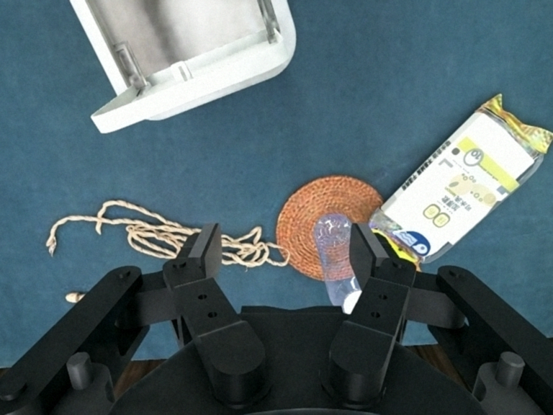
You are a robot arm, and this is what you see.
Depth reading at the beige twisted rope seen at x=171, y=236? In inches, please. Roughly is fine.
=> 19 in
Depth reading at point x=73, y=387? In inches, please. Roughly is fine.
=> 3 in
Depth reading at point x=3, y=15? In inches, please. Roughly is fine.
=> 15 in
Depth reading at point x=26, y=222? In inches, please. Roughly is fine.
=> 19 in
